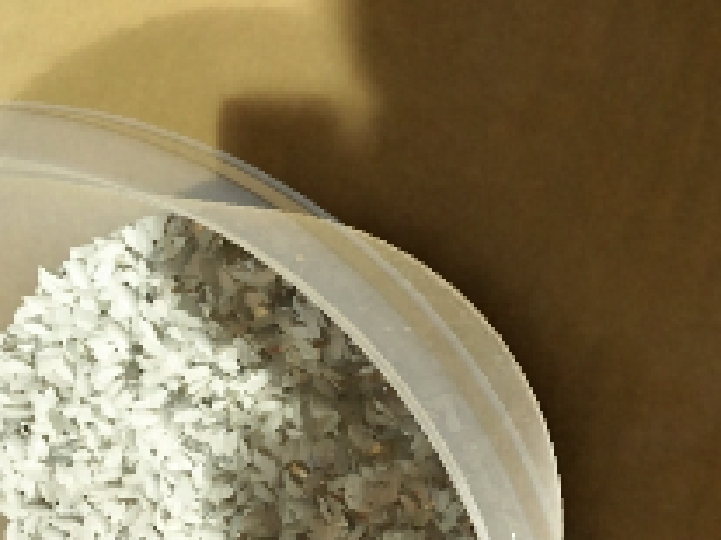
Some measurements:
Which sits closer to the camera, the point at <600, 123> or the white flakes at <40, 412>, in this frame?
The point at <600, 123>, I think.
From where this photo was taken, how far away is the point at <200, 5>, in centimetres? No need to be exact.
Roughly 18 cm from the viewpoint.
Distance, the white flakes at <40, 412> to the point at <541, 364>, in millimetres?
Somewhere around 93 mm.
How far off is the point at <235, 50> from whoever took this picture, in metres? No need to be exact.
The point at <235, 50> sits about 0.18 m away.
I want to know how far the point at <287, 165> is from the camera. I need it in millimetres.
Looks like 180 mm.
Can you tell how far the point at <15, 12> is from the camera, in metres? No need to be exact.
0.20 m from the camera.
